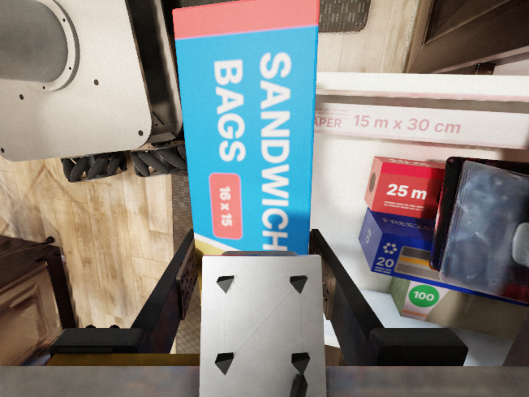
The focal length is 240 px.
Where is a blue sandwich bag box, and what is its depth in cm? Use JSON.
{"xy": [272, 70], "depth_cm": 10.5}
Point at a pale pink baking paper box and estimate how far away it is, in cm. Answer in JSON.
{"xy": [493, 126], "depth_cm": 26.3}
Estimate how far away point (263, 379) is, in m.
0.052
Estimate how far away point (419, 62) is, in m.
0.473
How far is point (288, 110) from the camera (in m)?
0.108
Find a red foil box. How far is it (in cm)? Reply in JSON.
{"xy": [390, 183], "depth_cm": 30.7}
